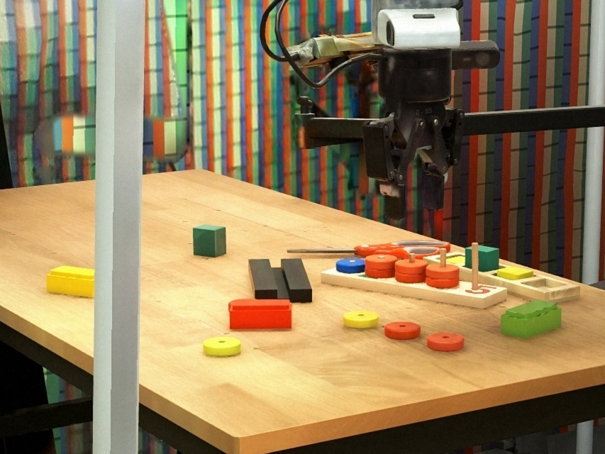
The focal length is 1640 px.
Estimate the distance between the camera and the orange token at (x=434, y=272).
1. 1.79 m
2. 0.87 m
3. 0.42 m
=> 1.
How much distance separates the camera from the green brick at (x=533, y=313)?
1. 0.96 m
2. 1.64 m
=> 2.
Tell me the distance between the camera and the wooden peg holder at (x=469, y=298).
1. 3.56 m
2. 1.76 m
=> 2.
